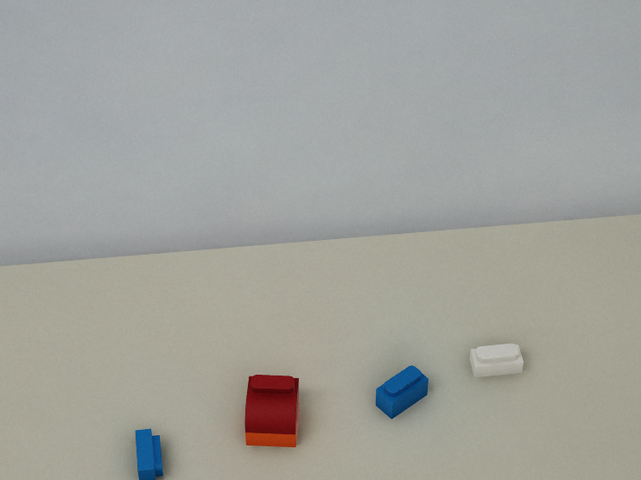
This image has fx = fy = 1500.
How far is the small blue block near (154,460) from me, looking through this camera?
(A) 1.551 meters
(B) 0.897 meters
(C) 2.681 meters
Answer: (B)
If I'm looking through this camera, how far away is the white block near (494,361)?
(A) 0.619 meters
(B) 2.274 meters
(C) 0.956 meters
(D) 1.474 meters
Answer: (C)
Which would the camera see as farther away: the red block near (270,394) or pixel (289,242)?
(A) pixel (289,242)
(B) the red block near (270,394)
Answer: (A)
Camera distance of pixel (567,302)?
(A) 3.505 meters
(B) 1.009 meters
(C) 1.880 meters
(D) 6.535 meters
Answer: (B)
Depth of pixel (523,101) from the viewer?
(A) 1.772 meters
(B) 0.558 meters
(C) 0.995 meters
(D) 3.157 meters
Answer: (C)
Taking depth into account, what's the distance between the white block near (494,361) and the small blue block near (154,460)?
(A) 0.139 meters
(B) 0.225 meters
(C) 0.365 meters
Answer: (B)
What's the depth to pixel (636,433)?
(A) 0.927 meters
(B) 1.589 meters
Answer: (A)
